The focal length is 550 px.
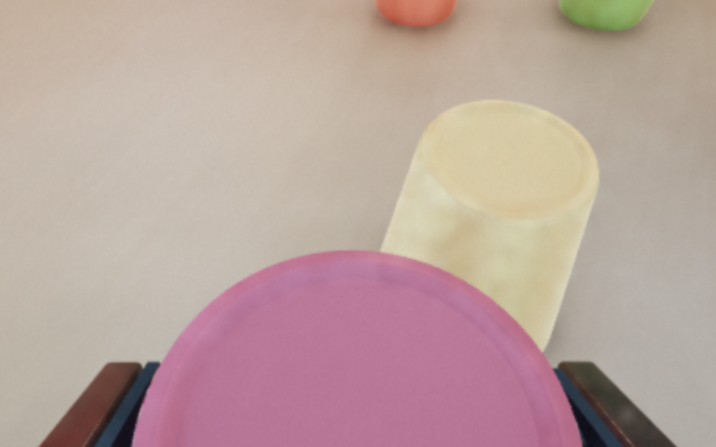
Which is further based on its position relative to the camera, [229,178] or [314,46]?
[314,46]

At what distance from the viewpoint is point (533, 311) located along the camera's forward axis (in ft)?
0.608

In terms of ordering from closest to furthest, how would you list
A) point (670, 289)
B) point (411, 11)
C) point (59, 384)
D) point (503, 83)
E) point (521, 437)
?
point (521, 437)
point (59, 384)
point (670, 289)
point (503, 83)
point (411, 11)

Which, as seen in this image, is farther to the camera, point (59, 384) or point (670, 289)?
point (670, 289)

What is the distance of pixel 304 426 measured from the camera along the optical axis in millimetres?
65

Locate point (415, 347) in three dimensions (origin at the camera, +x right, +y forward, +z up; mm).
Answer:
(7, 72, -16)

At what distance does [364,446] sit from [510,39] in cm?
34.6

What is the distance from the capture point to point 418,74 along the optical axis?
0.337 meters

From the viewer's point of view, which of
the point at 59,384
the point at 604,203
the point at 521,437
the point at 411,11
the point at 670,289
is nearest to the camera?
the point at 521,437

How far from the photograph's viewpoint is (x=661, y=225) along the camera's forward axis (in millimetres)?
267

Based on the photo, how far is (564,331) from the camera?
228 mm

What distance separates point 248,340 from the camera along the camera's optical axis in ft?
0.235

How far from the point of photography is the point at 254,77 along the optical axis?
330mm

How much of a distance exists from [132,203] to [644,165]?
0.844 feet

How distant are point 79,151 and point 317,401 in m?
0.267

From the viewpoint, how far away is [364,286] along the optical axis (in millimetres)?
78

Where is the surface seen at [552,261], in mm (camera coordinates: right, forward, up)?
(58, 170, -12)

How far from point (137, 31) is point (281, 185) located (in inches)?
6.81

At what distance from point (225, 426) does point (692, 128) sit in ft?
1.066

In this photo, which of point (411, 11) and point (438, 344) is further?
point (411, 11)

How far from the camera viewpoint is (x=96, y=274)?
23.6cm

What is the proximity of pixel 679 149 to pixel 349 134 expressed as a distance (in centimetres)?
17.3

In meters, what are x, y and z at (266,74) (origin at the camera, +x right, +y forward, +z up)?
(-0.055, 0.333, 0.089)
